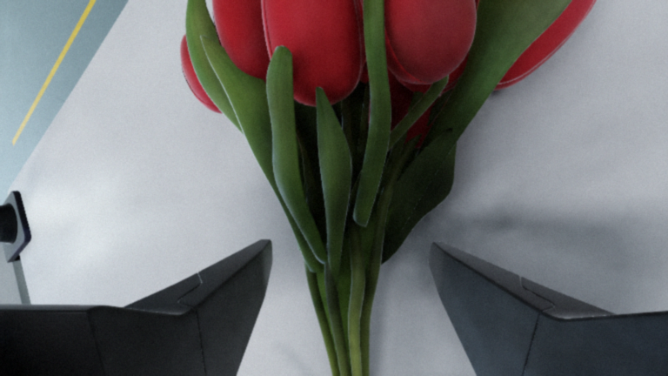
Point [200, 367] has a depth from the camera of 0.060 m.
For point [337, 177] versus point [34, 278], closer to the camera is point [337, 177].
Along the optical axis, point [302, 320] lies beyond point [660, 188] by 0.071 m.
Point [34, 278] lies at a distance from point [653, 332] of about 0.541 m.
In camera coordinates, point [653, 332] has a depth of 0.040 m.
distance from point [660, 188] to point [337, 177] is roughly 0.114 m
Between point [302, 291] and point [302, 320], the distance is 0.018 m.
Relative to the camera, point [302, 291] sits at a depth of 0.167 m.
